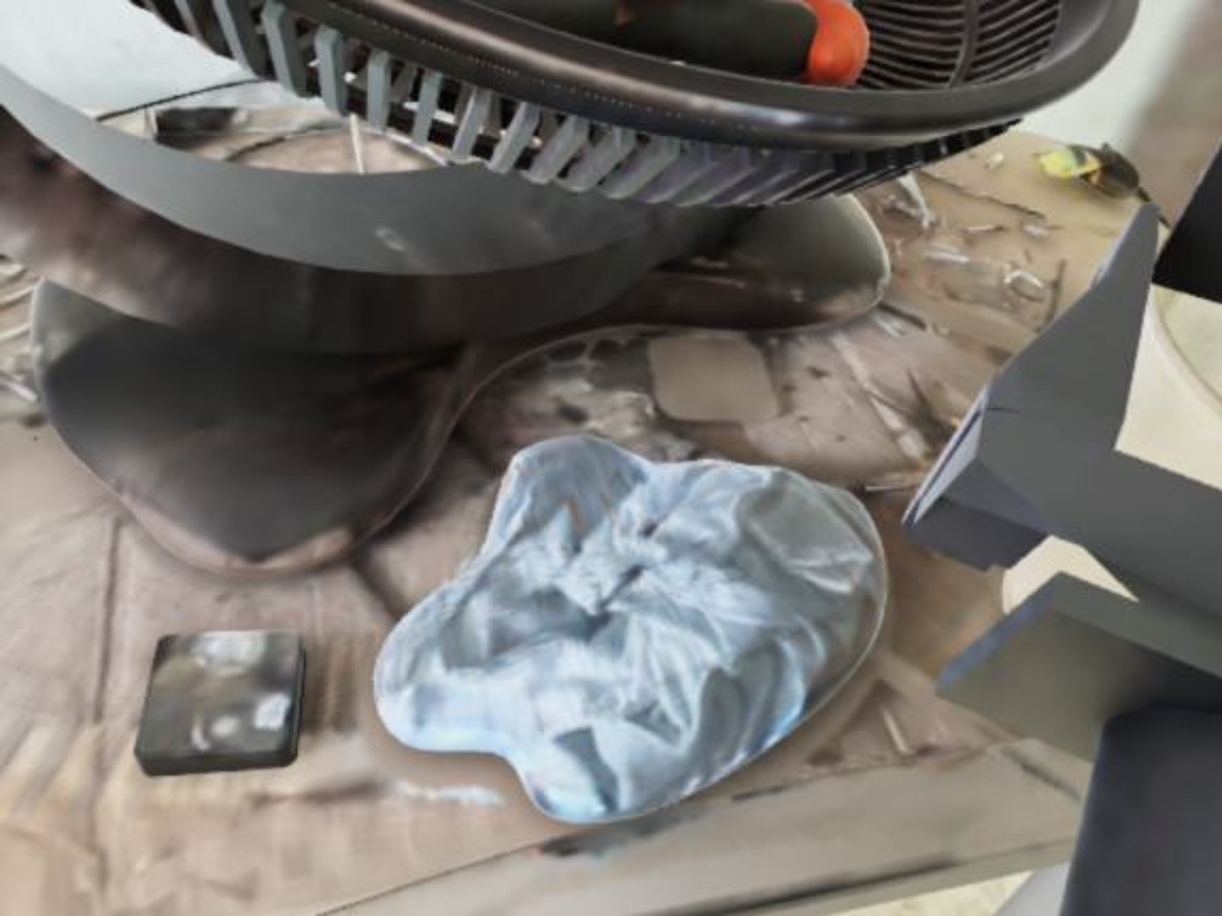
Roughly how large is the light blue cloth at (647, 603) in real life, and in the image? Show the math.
Actual span ≈ 14.8 cm
Edges: (544, 811), (719, 461)
Span in the image = sqrt((719 - 544)^2 + (811 - 461)^2) = 391 px
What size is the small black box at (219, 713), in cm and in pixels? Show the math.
Actual span ≈ 4.8 cm
Edges: (216, 631), (222, 771)
Span in the image = sqrt((222 - 216)^2 + (771 - 631)^2) = 140 px
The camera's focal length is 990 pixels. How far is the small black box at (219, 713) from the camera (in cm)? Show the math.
Distance from the camera = focal length * actual span / span in the image = 990 * 4.8 / 140 = 33.9 cm
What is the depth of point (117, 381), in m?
0.400
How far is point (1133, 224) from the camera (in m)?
0.193
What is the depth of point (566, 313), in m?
0.482
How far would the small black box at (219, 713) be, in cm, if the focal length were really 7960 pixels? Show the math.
Distance from the camera = focal length * actual span / span in the image = 7960 * 4.8 / 140 = 272.9 cm
